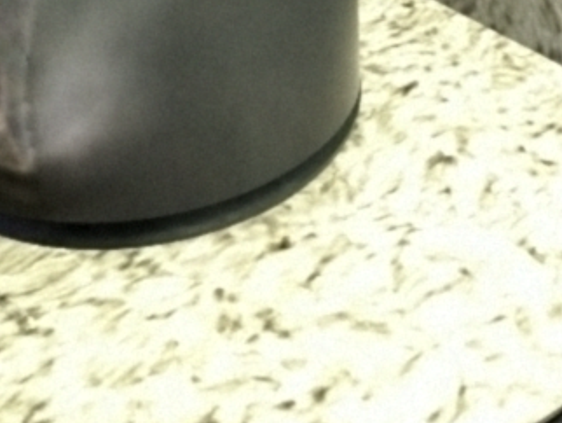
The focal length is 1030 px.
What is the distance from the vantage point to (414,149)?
1.470ft

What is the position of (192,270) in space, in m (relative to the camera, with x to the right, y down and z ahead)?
(-0.033, 0.022, 0.395)

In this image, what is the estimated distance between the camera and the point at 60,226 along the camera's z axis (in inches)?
16.49

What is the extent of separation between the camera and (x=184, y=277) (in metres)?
0.393

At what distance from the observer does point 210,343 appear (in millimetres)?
364

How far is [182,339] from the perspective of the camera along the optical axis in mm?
366

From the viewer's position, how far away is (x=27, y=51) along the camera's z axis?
0.359m

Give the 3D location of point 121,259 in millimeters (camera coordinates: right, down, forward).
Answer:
(-61, 18, 403)

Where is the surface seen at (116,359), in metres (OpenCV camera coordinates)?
(-0.056, 0.050, 0.361)

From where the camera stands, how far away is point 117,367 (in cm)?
35.8

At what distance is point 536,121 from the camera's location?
459mm

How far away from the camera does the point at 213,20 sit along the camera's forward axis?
0.362 meters
